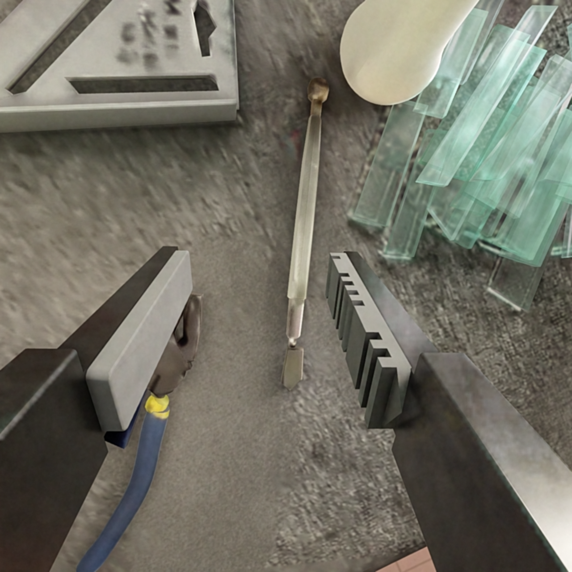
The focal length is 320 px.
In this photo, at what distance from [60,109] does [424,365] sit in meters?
0.214

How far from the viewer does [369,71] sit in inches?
6.85

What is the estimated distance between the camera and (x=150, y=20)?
0.585ft

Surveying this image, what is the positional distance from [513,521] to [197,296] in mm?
170

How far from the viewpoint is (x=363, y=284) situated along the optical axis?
64 mm

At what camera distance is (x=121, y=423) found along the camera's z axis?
0.143 ft

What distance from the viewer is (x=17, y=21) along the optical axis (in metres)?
0.174

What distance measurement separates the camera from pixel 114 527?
188 mm

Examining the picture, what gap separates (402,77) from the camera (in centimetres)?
17.2

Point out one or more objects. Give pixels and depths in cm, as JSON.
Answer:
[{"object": "glass cutter", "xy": [296, 304], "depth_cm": 19.0}, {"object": "grey speed square", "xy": [141, 36], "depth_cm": 17.8}, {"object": "glass strip", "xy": [377, 183], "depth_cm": 19.6}, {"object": "blue handled pliers", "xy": [151, 441], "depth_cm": 18.5}]

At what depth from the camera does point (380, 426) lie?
48 mm

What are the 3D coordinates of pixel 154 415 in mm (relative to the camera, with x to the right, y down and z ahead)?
(-76, 75, 184)

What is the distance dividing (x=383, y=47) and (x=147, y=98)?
0.128 meters

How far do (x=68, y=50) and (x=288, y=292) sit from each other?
0.596ft

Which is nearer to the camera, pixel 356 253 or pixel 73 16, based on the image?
pixel 356 253

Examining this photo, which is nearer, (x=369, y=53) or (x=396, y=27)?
(x=396, y=27)

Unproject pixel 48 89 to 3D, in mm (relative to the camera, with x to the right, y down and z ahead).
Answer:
(-131, -108, 175)
